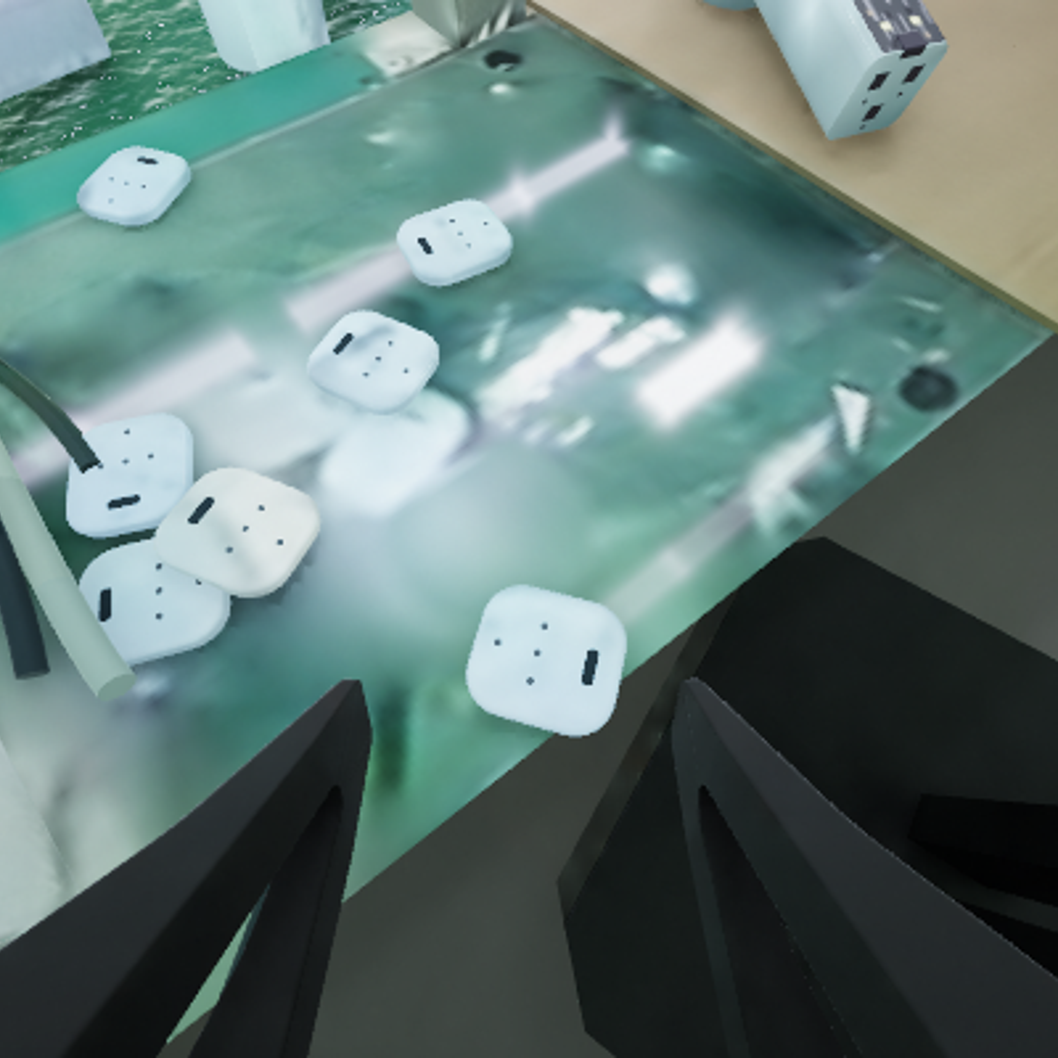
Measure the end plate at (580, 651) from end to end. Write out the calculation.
True span ≈ 3.6 cm
Opposite edges: (476, 639), (618, 679)
Span in the image = √((618 - 476)² + (679 - 639)²) = 148 px
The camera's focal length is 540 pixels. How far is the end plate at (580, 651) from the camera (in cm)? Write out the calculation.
Depth = focal length × true span / span in the image = 540 × 3.6 / 148 = 13.1 cm
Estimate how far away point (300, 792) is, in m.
0.064
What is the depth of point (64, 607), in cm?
12.9
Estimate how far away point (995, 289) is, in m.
0.180
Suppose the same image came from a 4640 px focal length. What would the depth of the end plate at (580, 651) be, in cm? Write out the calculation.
Depth = focal length × true span / span in the image = 4640 × 3.6 / 148 = 112.9 cm
